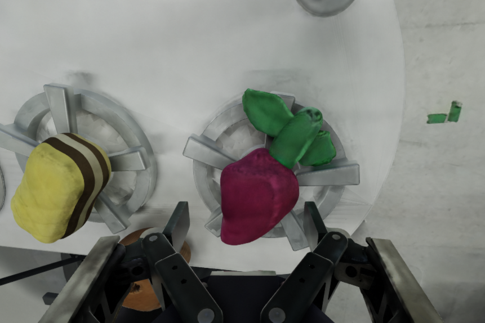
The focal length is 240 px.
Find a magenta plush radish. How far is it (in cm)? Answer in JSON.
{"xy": [258, 201], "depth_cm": 16.2}
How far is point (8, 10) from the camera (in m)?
0.19
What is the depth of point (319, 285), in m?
0.10
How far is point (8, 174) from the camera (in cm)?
25.2
